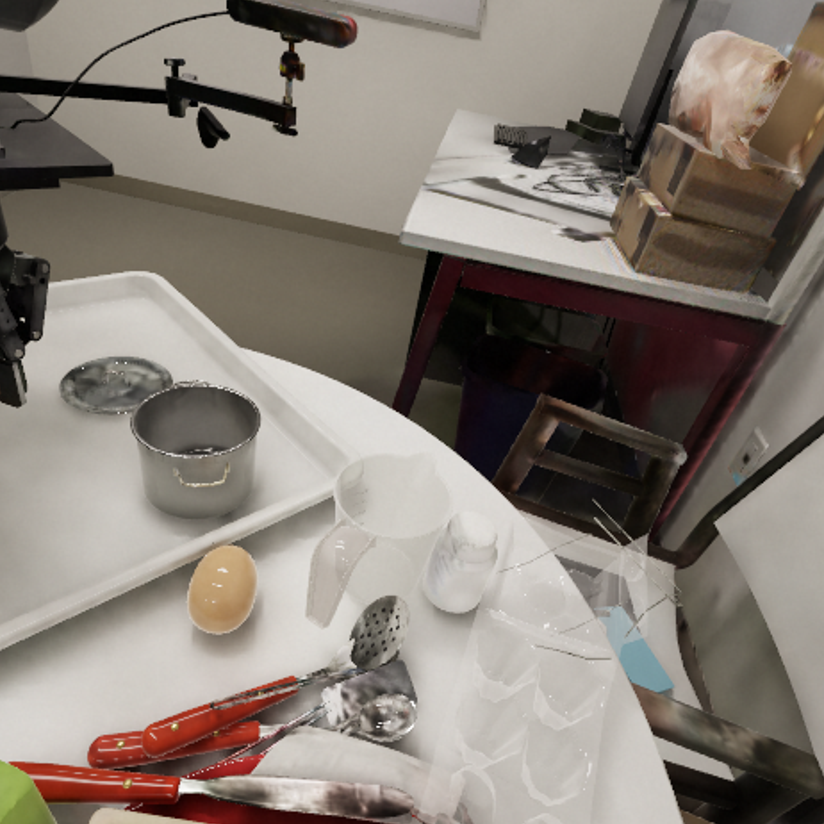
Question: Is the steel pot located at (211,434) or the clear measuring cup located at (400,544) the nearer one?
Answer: the clear measuring cup

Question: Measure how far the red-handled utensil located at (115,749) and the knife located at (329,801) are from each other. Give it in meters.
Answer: 0.120 metres

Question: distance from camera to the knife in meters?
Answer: 0.292 metres

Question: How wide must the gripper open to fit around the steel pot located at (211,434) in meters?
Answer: 0.086 metres

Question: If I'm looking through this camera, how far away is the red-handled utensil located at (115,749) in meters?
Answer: 0.312 metres

